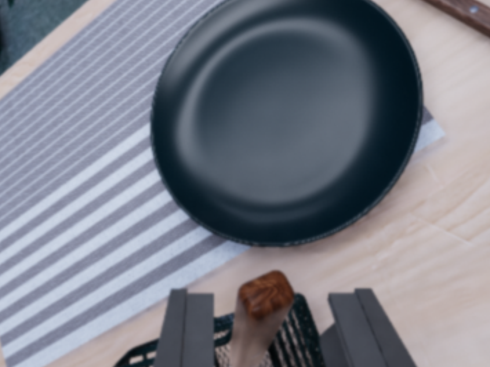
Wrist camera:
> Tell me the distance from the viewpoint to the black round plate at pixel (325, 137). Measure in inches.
Approximately 11.4 inches.
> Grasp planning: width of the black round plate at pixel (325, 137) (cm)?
Approximately 21.1 centimeters.
